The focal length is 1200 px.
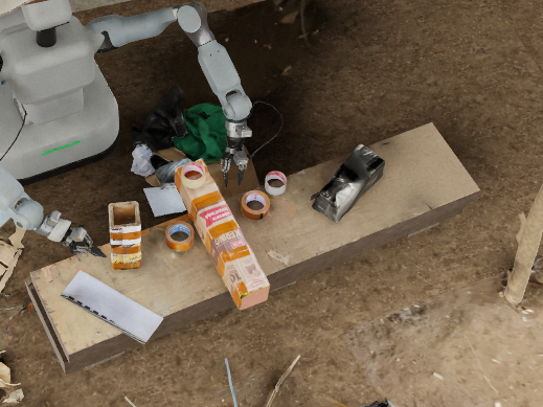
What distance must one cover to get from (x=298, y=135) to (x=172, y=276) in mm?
1046

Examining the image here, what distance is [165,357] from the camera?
14.406 ft

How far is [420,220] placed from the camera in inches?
179.75

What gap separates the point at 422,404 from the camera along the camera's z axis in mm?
4347

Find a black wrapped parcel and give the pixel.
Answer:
(334, 193)

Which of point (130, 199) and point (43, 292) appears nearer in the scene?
point (43, 292)

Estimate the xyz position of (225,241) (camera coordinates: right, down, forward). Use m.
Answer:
(-0.163, 0.134, 4.251)

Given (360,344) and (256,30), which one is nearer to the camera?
(360,344)

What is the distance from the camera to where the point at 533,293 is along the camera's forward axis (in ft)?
15.358

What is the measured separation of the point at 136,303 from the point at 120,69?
1371 mm

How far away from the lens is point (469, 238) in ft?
15.759

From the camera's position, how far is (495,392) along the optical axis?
4423 millimetres

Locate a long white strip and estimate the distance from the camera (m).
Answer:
(85, 286), 4.224 m

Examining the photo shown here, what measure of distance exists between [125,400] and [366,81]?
1836 mm

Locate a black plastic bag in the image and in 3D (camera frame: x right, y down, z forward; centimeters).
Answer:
[156, 133], at (-47.5, -28.9, 494.1)

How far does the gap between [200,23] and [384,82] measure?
1.332m

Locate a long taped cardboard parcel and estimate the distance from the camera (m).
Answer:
(233,253), 4.227 m

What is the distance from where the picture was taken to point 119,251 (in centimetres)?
417.0

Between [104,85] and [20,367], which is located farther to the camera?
[104,85]

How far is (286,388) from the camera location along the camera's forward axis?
4.344m

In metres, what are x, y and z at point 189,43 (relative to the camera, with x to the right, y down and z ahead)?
(-0.362, -0.711, 5.312)
